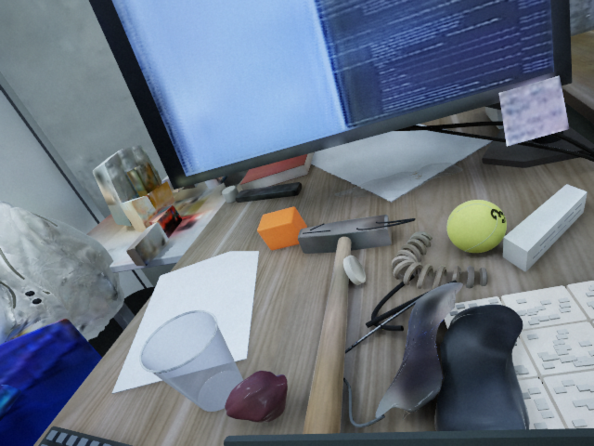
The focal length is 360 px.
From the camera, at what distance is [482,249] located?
17.74 inches

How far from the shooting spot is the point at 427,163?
735mm

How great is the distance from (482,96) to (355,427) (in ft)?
1.506

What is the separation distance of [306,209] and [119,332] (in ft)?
2.922

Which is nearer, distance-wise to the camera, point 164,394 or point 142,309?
point 164,394

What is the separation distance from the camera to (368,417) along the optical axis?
0.344 meters

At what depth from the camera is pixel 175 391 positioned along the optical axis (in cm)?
45.5

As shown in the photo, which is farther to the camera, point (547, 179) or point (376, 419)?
point (547, 179)

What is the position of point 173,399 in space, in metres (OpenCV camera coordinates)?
(-0.154, 0.219, 0.446)

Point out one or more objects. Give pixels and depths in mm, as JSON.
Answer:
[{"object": "hammer", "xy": [329, 349], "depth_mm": 381}, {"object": "grey coil", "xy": [401, 258], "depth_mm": 483}, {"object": "grey curved sheet", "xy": [426, 312], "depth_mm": 364}, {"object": "plum", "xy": [263, 406], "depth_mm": 345}, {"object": "white long block", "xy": [523, 244], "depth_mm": 416}, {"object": "clear plastic cup", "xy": [205, 382], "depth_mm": 378}]

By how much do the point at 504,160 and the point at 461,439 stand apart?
61.4 cm

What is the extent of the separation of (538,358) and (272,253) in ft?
1.403

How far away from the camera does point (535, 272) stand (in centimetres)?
41.8

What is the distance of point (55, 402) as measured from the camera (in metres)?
0.836

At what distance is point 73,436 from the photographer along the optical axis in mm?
418

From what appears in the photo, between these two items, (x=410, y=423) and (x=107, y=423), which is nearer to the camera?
(x=410, y=423)

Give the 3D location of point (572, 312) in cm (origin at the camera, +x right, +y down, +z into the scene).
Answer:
(26.8, 8.7, 34.9)

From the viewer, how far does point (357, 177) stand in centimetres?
79.3
